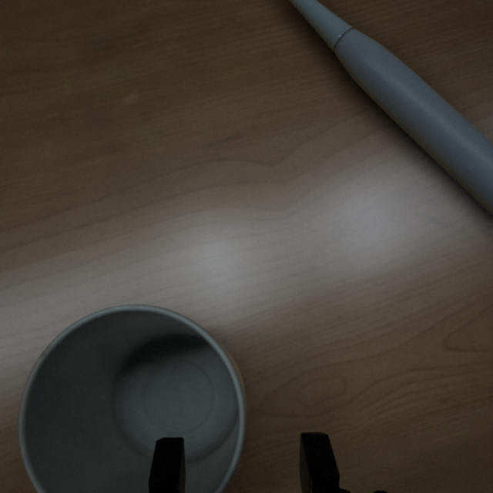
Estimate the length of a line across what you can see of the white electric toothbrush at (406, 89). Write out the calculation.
Real size ≈ 2.3 cm
Edge pixels: (386, 112), (419, 77)
Size in pixels = √((419 - 386)² + (112 - 77)²) = 48 px
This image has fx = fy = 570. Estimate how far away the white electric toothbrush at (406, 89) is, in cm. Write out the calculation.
Distance from the camera = focal length · real size / size in pixels = 570 · 2.3 / 48 = 27.3 cm
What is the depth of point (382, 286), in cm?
28.7
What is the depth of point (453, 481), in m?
0.270
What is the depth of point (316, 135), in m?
0.303
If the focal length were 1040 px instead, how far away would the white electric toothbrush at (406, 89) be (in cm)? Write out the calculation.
Distance from the camera = focal length · real size / size in pixels = 1040 · 2.3 / 48 = 49.8 cm
